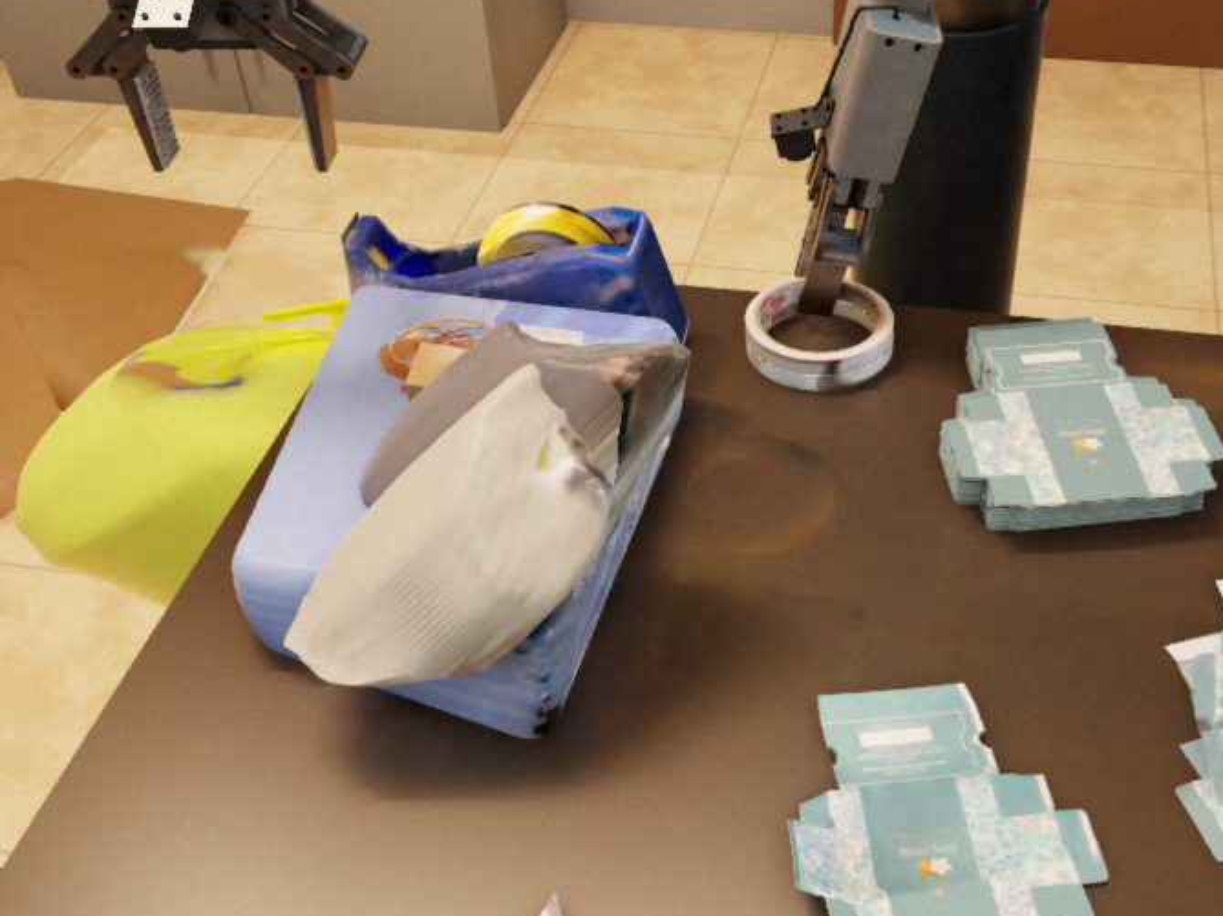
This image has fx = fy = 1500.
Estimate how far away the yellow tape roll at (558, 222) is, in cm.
95.1
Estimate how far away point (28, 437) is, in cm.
204.6
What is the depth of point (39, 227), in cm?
255.3
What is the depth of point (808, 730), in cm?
75.9
